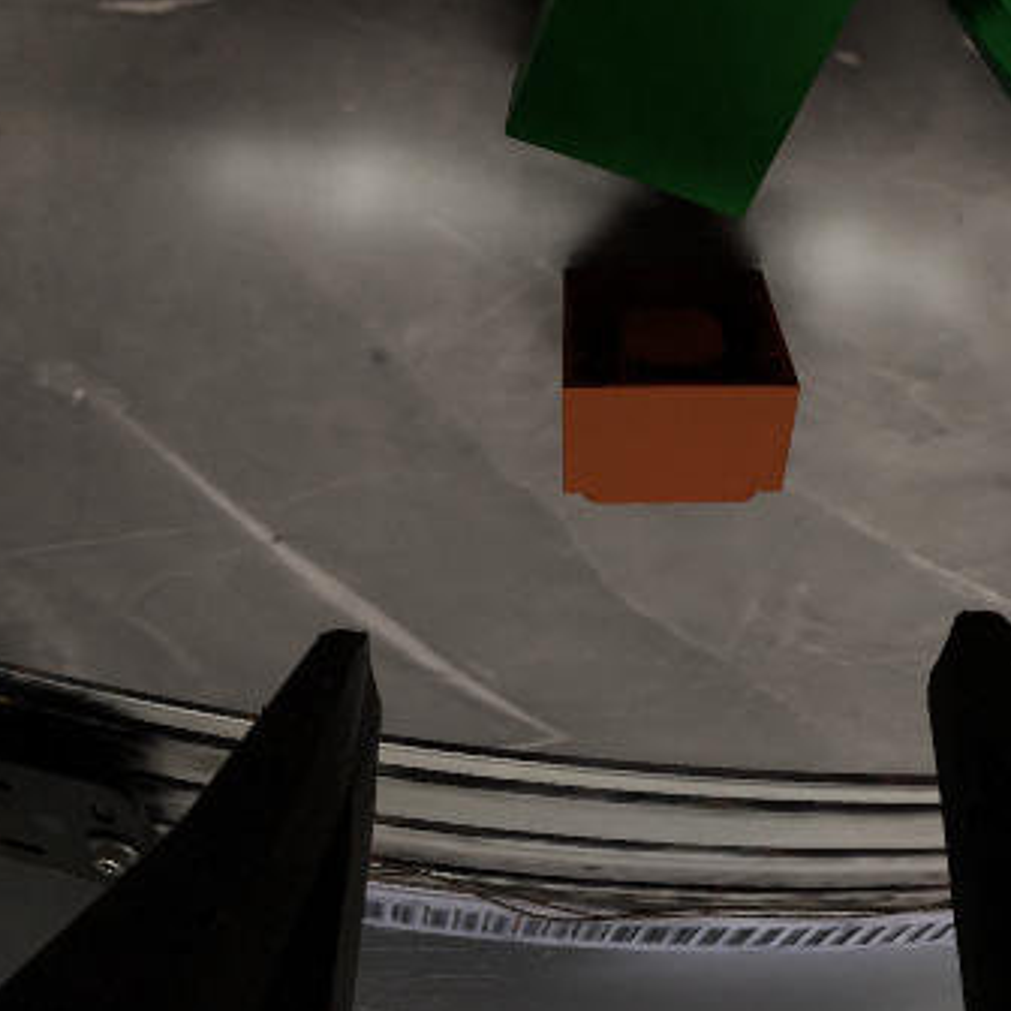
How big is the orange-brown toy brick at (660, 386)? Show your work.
Physical size: about 3.1 cm
Edges: (563, 386), (799, 386)
Apparent size = 799 - 563 = 236 px
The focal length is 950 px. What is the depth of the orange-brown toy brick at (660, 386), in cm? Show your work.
Depth = focal length * physical size / apparent size = 950 * 3.1 / 236 = 12.5 cm
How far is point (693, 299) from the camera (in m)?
0.150
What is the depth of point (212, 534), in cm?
18.8
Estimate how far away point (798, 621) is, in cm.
20.3
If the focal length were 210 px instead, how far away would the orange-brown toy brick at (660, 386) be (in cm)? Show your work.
Depth = focal length * physical size / apparent size = 210 * 3.1 / 236 = 2.8 cm
